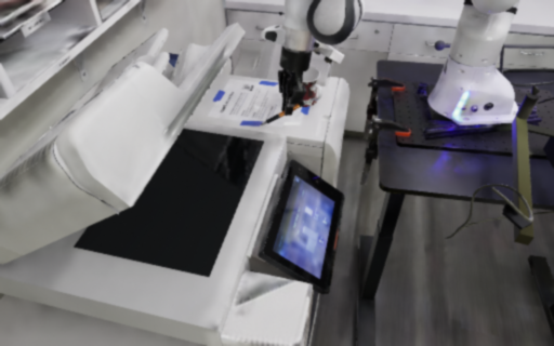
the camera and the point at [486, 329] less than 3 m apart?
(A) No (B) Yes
(B) Yes
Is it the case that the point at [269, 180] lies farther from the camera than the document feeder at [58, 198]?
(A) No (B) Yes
(B) Yes
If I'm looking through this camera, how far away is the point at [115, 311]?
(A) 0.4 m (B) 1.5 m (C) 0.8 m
(C) 0.8 m
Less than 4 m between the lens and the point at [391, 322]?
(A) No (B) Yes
(B) Yes
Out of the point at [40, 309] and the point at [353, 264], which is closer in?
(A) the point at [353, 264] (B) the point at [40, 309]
(B) the point at [40, 309]
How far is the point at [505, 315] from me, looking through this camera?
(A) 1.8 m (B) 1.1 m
(A) 1.8 m
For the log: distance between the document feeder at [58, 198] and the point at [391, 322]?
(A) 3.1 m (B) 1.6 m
(B) 1.6 m
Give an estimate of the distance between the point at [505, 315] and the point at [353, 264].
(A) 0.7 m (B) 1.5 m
(A) 0.7 m
